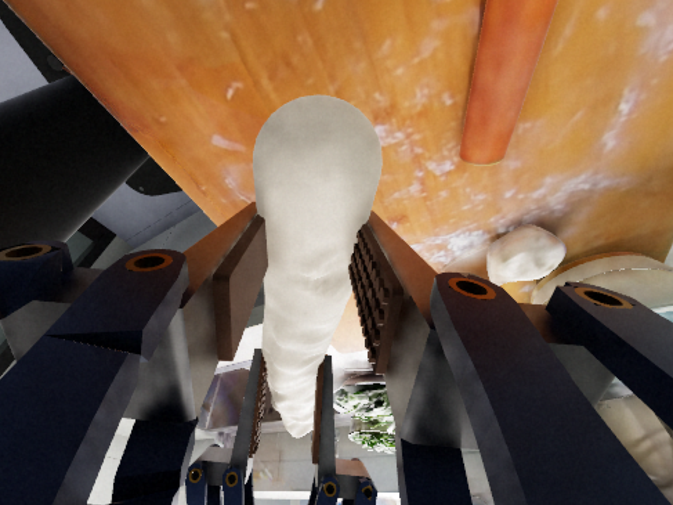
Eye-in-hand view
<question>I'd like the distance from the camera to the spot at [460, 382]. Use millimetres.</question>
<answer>30</answer>
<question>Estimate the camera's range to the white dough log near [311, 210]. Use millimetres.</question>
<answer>73</answer>
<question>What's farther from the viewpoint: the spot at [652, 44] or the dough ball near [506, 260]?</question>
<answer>dough ball near [506, 260]</answer>
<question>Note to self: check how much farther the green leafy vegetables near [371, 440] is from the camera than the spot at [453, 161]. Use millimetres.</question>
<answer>442</answer>
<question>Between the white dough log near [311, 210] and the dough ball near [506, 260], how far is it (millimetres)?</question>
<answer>276</answer>
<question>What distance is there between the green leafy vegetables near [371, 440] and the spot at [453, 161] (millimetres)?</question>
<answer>685</answer>
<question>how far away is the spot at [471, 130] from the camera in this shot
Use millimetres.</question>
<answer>202</answer>
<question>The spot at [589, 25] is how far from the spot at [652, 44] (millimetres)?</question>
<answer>44</answer>
